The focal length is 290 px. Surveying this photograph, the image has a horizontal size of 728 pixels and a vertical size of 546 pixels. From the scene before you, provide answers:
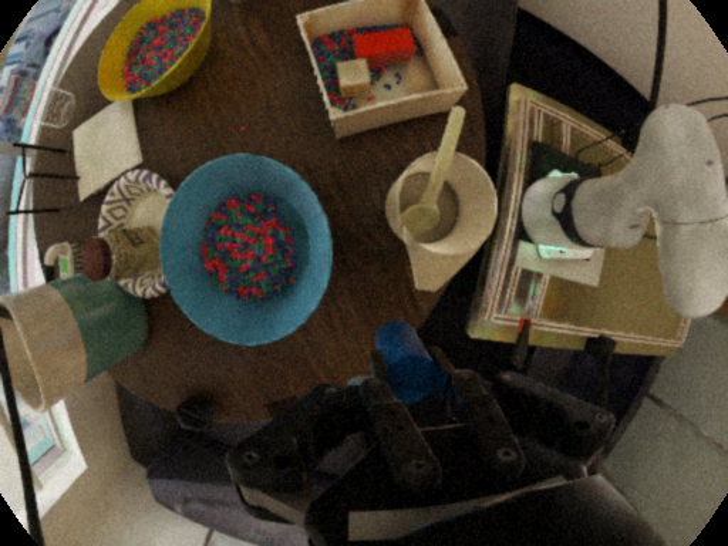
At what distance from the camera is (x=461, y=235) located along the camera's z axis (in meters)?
0.25

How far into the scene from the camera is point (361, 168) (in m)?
0.29

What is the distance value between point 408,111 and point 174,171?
0.28m

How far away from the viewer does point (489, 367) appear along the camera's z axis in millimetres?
1468

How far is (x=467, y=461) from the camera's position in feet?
0.23

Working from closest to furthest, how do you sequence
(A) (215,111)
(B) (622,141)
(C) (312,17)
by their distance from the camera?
(C) (312,17)
(A) (215,111)
(B) (622,141)

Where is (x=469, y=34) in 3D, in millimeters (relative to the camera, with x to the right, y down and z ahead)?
(402, -903, 801)

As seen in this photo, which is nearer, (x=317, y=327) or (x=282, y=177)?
(x=282, y=177)

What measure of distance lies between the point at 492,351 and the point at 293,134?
59.56 inches

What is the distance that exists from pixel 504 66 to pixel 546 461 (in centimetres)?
123.5

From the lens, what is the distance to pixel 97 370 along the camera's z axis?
22.7 cm

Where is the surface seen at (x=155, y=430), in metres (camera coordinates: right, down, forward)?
(-0.882, 0.665, 0.894)

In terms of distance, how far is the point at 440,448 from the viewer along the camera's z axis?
3.06 inches

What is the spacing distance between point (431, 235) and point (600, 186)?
0.920ft

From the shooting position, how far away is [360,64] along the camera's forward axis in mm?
237

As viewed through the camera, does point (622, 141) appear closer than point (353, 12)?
No

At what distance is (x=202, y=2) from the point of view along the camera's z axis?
205mm

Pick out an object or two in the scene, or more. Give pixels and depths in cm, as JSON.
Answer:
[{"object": "yellow bowl", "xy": [110, 67], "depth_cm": 20.9}, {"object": "toy letter block", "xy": [353, 81], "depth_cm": 24.0}, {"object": "folded paper napkin", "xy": [100, 148], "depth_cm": 26.8}, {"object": "wooden box", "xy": [434, 71], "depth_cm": 26.5}, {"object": "blue bowl", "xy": [269, 320], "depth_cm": 27.8}]
